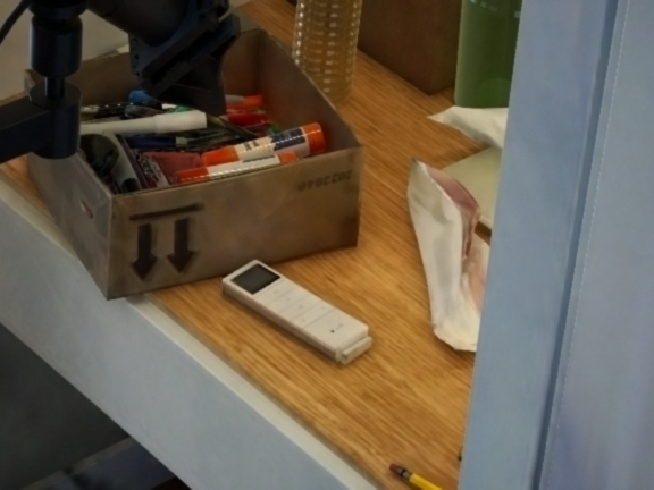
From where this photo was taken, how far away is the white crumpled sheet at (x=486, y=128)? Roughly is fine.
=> 2.4 m
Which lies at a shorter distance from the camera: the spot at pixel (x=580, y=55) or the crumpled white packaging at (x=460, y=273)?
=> the spot at pixel (x=580, y=55)
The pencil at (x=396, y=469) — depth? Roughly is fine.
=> 2.0 m
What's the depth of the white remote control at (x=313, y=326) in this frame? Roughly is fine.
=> 2.2 m
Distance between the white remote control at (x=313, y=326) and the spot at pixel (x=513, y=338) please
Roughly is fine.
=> 0.5 m
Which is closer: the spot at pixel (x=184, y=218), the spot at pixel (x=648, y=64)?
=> the spot at pixel (x=648, y=64)
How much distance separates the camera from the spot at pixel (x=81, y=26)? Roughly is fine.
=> 1.4 m
